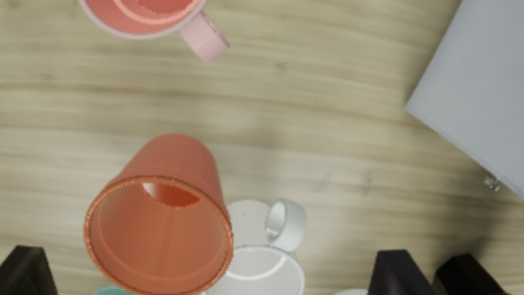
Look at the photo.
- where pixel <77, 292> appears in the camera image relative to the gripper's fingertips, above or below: below
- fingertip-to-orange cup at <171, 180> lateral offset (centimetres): left by 2.0
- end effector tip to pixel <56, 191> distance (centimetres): 19.8
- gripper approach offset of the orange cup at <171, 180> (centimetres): 6.1
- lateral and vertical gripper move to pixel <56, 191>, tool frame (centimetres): left by 12.5 and down by 4.7
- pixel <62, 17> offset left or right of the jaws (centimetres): left by 10.0
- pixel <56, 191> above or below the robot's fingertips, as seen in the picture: above
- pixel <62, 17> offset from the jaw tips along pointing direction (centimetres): 13.7
